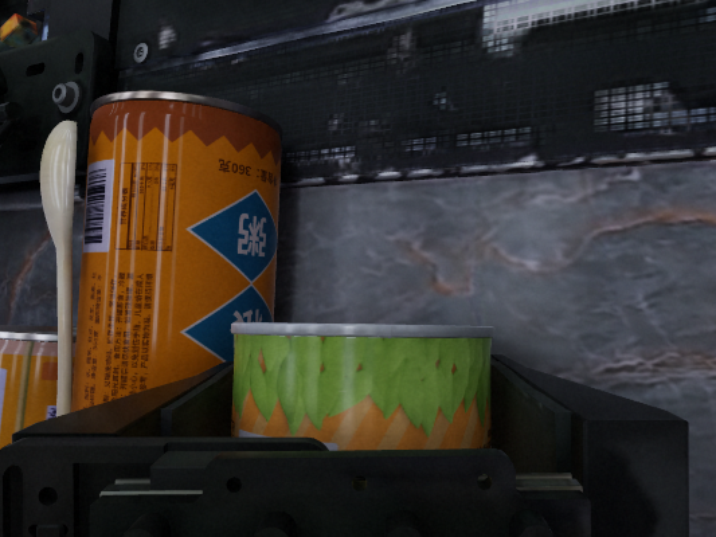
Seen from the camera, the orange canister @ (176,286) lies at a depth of 17.8 cm.
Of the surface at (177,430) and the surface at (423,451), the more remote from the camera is the surface at (177,430).
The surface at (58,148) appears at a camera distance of 18.2 cm.
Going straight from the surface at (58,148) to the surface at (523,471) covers 16.7 cm.
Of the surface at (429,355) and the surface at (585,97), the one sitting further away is the surface at (585,97).
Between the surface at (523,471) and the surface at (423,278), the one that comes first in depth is the surface at (523,471).
